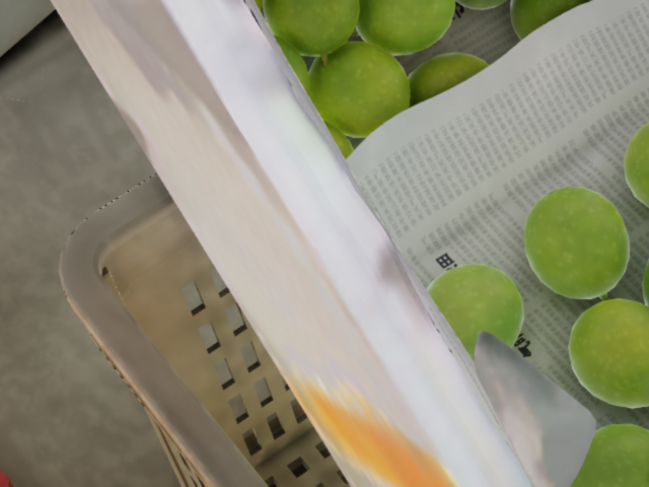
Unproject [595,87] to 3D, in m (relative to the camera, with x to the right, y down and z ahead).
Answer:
(0.153, -0.088, 1.165)

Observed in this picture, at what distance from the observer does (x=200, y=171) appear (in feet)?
3.495

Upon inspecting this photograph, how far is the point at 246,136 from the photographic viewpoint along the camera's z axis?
913 mm

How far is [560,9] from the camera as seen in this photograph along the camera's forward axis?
1169 millimetres

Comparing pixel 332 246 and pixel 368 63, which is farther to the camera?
pixel 368 63

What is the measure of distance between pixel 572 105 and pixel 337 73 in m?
0.135

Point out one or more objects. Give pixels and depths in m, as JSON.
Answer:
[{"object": "white foam fruit crate", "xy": [338, 319], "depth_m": 0.969}]

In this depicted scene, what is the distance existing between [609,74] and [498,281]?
0.167 metres

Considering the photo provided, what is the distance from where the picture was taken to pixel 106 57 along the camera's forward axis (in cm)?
111.4

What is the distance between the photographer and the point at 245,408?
1393mm

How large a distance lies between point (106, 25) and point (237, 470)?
24.2cm

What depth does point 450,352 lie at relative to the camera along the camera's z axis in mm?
933

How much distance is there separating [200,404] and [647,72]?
31.6 cm

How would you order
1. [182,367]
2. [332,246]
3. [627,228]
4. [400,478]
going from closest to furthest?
[332,246], [400,478], [627,228], [182,367]

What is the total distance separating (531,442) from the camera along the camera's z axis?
0.931 metres

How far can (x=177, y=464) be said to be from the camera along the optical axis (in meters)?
1.372

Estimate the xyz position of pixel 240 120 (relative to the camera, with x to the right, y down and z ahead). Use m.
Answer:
(-0.037, -0.054, 0.911)

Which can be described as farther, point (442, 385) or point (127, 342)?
point (127, 342)
